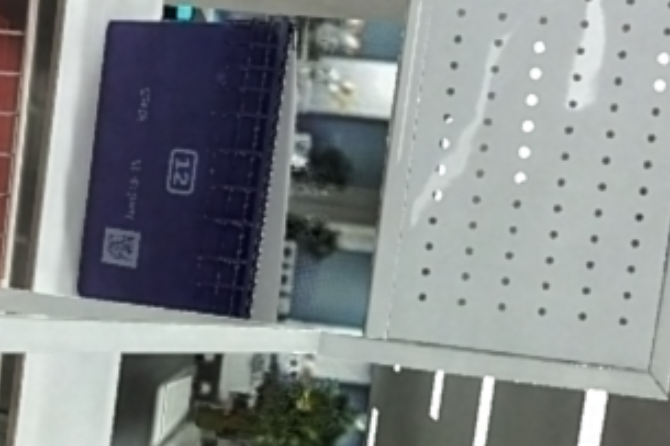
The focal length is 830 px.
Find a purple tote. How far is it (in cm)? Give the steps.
Pixel: (152, 214)
Edges: (92, 149), (289, 171)
Size in pixels = sqrt((289 - 92)**2 + (171 - 149)**2) = 198 px
Actual size ~ 36.3 cm
Depth = focal length * actual size / size in pixels = 830 * 36.3 / 198 = 152.2 cm
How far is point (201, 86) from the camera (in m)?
1.38
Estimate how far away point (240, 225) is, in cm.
137.7
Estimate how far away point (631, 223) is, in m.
0.50
